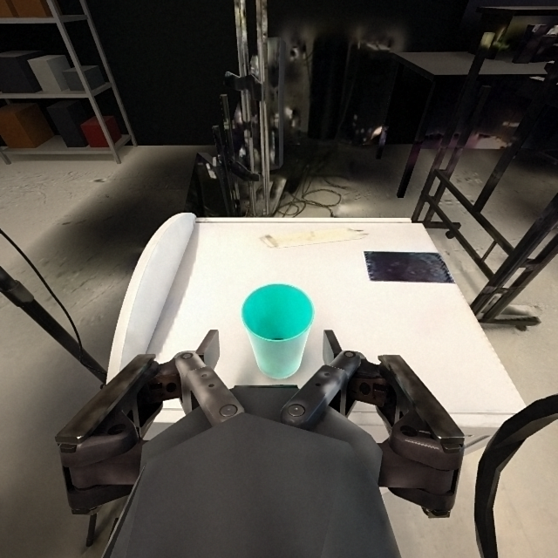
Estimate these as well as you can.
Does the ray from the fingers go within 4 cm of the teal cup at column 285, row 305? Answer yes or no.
Yes

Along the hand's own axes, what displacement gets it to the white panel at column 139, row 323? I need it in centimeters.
Left: 11 cm, up: 0 cm, forward: 3 cm

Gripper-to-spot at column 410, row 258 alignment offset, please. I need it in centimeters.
Right: 16 cm, up: 4 cm

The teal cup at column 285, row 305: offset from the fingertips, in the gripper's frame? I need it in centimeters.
Right: 1 cm, up: 2 cm, forward: 2 cm

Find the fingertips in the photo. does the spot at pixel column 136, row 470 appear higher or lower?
Lower

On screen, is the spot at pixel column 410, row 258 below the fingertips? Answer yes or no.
No

